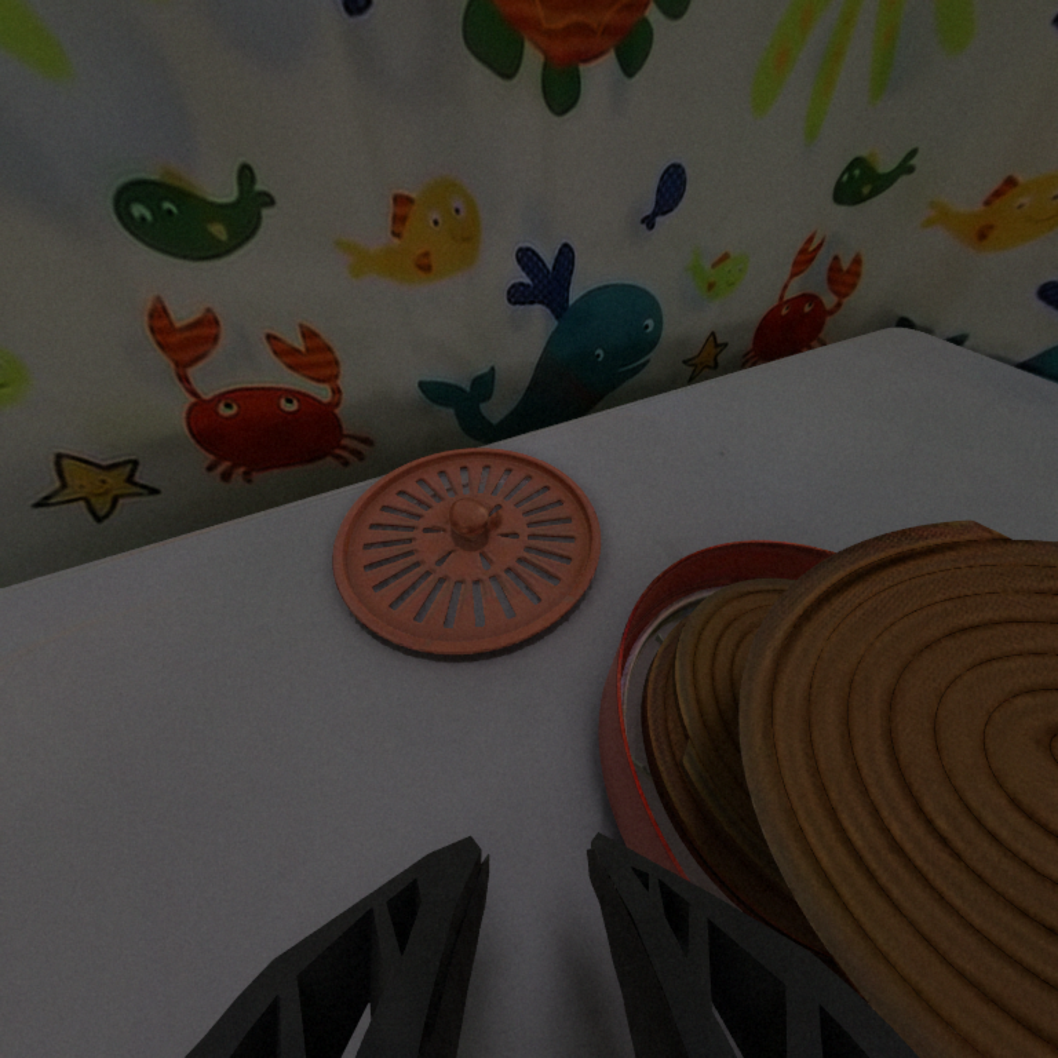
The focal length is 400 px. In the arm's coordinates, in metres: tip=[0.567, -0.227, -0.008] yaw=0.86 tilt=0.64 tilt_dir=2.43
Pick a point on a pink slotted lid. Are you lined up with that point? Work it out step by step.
Pink slotted lid: pixel (455, 525)
Going straight down, the gripper lands at: (532, 869)
Offset right in the picture ~ -0.045 m
Offset up in the picture ~ 0.152 m
Picture right, in the arm's axes = (cos(yaw), sin(yaw)) = (cos(0.86), sin(0.86)) = (0.652, 0.758)
Picture up, in the arm's axes = (-sin(yaw), cos(yaw)) = (-0.758, 0.652)
Move = offset right * picture right + offset up * picture up = -0.045 * (0.652, 0.758) + 0.152 * (-0.758, 0.652) = (-0.145, 0.065) m
Target = tip + move = (0.567, -0.227) + (-0.145, 0.065) = (0.422, -0.162) m
Distance to move = sqrt((-0.145)**2 + 0.065**2) = 0.159 m
Lined up (within 0.02 m)? 0.159 >= 0.02, so no
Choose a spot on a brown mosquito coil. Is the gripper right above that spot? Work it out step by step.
Brown mosquito coil: pixel (670, 744)
Going straight down, the gripper lands at: (532, 869)
Offset right in the picture ~ 0.049 m
Offset up in the picture ~ 0.033 m
Picture right, in the arm's axes = (cos(yaw), sin(yaw)) = (cos(0.86), sin(0.86)) = (0.652, 0.758)
Picture up, in the arm's axes = (-sin(yaw), cos(yaw)) = (-0.758, 0.652)
Move = offset right * picture right + offset up * picture up = 0.049 * (0.652, 0.758) + 0.033 * (-0.758, 0.652) = (0.007, 0.059) m
Target = tip + move = (0.567, -0.227) + (0.007, 0.059) = (0.574, -0.168) m
Distance to move = sqrt(0.007**2 + 0.059**2) = 0.059 m
Lined up (within 0.02 m)? 0.059 >= 0.02, so no
